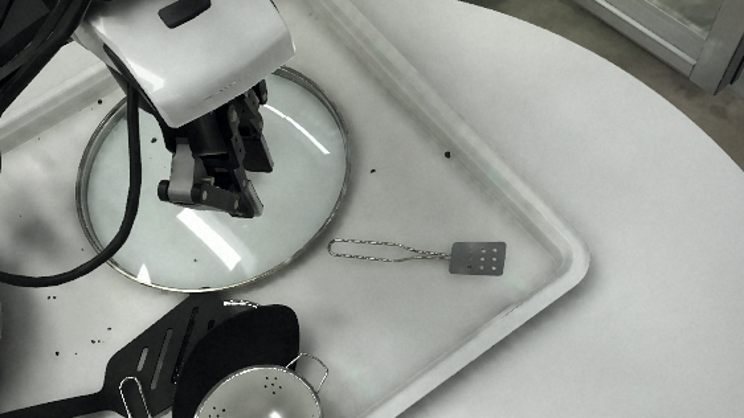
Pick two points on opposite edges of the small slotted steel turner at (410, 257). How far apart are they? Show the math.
True span ≈ 14.1 cm
Edges: (333, 256), (504, 259)
Span in the image = √((504 − 333)² + (259 − 256)²) = 171 px
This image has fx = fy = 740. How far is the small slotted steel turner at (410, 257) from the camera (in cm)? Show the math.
Distance from the camera = focal length × true span / span in the image = 740 × 14.1 / 171 = 61.0 cm
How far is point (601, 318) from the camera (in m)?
0.588
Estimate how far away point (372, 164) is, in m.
0.659
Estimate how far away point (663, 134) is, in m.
0.657
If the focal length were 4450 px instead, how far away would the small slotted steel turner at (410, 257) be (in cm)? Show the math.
Distance from the camera = focal length × true span / span in the image = 4450 × 14.1 / 171 = 366.9 cm
